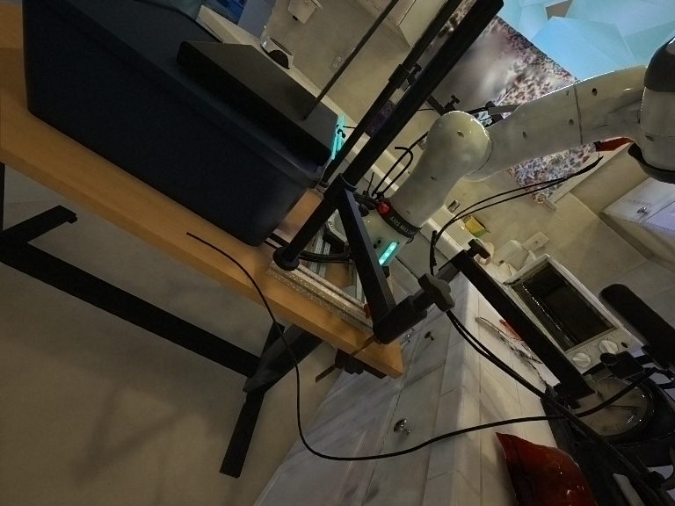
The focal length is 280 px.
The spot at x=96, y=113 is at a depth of 459 mm.
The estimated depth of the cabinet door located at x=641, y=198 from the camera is 1196 mm.
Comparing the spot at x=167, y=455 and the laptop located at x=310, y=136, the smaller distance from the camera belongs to the laptop located at x=310, y=136.
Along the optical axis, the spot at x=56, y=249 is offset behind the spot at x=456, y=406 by 671 mm.
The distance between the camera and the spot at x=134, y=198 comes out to 486 mm.
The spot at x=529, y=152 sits 547 mm from the camera.
